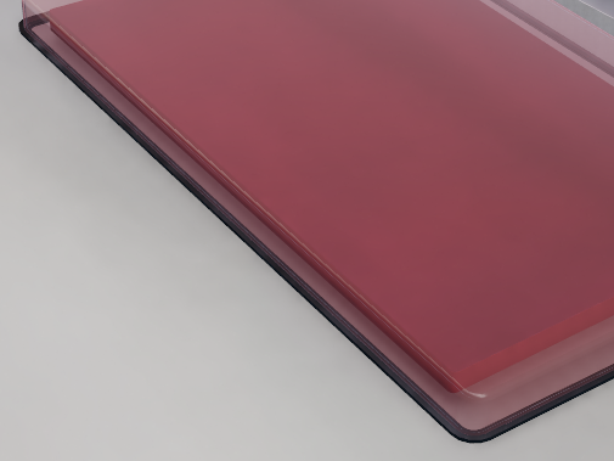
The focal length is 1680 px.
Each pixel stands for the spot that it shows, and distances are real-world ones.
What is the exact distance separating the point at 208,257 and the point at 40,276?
2.5 centimetres

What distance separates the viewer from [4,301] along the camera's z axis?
0.814 feet

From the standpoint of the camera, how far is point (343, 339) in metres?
0.242

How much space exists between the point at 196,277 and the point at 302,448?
40mm

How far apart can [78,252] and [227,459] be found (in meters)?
0.051

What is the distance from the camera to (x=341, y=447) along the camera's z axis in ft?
0.735

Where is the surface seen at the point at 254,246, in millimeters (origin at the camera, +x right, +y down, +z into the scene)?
(-8, 2, 259)

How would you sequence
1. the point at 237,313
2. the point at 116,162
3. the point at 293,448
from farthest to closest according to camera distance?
the point at 116,162 > the point at 237,313 > the point at 293,448

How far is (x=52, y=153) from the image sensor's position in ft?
0.918

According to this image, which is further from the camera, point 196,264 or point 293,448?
point 196,264

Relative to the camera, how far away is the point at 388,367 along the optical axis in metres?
0.236

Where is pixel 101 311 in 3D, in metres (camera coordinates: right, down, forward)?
(-0.030, 0.012, 0.246)

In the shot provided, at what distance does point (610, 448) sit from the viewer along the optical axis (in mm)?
225

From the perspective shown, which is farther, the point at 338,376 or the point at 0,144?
the point at 0,144

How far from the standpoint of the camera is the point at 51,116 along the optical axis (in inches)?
11.39

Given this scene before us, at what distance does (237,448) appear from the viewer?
224mm

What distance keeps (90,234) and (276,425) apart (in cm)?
5.2

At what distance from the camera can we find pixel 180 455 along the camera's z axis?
22.2cm

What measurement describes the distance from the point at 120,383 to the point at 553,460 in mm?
60

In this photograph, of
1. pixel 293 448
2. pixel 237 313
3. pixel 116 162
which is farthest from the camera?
pixel 116 162

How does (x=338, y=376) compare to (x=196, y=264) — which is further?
(x=196, y=264)

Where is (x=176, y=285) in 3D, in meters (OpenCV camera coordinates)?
(-0.019, 0.008, 0.252)

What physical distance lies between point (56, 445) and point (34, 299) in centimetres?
3.2
